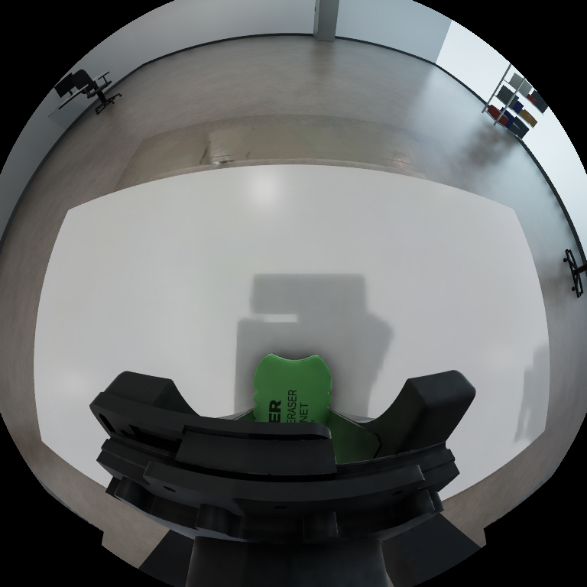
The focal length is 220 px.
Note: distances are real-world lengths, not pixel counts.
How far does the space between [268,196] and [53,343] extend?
34.2 centimetres

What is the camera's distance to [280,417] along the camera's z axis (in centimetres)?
13.5

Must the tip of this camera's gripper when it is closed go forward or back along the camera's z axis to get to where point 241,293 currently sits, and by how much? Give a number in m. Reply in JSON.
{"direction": "forward", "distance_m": 0.036}

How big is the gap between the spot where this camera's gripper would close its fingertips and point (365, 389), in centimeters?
6.4

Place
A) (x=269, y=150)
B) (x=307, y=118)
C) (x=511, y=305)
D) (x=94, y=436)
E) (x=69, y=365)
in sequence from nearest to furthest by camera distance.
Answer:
(x=94, y=436) < (x=69, y=365) < (x=511, y=305) < (x=269, y=150) < (x=307, y=118)

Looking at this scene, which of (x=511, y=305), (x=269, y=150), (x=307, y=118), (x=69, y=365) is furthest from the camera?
(x=307, y=118)

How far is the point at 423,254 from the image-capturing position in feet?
0.635

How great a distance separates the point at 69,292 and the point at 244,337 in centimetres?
25.3

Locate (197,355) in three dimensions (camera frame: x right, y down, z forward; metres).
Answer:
(-0.080, 0.051, 0.164)

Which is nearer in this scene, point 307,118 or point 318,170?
point 318,170

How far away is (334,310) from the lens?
177 millimetres

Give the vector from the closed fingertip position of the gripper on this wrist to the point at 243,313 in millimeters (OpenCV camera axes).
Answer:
(-38, -72, 31)

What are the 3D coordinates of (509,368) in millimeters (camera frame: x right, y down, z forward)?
(260, 90, 159)

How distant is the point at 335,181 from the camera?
21.6cm

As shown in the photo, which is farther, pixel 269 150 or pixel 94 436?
pixel 269 150

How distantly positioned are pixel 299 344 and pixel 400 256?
0.127 metres

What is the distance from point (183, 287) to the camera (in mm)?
180

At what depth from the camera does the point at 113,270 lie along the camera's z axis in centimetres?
18.4

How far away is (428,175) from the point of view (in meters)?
1.208

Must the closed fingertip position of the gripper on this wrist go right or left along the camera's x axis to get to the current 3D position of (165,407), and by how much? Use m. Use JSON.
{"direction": "left", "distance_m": 0.030}

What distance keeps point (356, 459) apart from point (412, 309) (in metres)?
0.143

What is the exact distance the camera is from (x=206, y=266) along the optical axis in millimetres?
186

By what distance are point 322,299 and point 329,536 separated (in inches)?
6.47

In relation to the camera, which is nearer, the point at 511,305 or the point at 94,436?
the point at 94,436

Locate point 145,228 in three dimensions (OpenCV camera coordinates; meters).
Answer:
(-0.166, -0.073, 0.199)

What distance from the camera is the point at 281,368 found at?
14.4 centimetres

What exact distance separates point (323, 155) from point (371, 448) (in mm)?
1494
